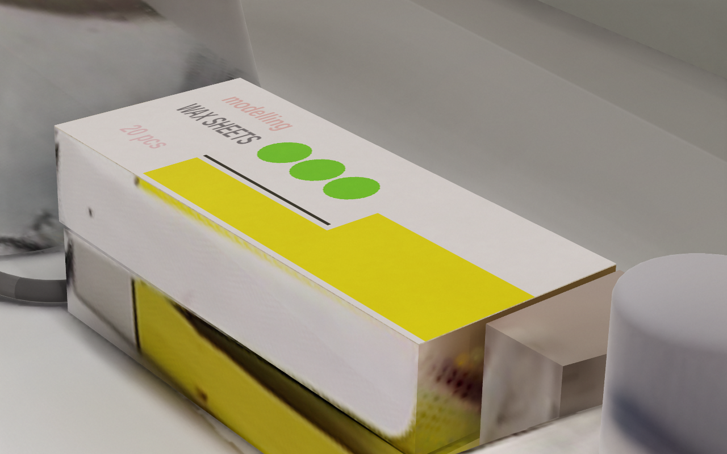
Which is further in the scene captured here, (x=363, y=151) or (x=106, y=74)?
(x=106, y=74)

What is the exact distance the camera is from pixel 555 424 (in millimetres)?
390

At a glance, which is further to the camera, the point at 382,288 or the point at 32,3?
the point at 32,3

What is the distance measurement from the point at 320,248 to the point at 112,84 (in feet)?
0.499

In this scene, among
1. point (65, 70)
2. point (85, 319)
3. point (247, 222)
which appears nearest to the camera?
point (247, 222)

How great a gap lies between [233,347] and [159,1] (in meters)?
0.155

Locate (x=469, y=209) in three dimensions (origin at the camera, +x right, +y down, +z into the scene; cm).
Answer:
(2.7, -0.4, 46.6)

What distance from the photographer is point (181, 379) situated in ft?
1.610

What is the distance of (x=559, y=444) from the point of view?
0.383 meters

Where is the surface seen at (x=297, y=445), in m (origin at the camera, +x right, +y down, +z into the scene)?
(-0.016, 0.054, 0.452)

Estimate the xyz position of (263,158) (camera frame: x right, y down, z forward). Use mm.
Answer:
(-27, -18, 494)

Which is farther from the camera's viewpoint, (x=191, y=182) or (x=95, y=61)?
(x=95, y=61)

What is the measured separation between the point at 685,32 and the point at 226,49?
0.223 m

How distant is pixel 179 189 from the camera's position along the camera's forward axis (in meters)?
0.474

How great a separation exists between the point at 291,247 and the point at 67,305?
0.114m

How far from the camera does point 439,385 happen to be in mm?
410

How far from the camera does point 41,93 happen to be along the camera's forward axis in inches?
21.97

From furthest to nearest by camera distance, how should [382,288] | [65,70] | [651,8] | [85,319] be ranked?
1. [651,8]
2. [65,70]
3. [85,319]
4. [382,288]

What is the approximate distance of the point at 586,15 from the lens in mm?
790

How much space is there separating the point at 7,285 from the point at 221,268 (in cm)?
10.3

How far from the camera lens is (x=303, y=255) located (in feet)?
1.443

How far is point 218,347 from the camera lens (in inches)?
18.53

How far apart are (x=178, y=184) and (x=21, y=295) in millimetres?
84
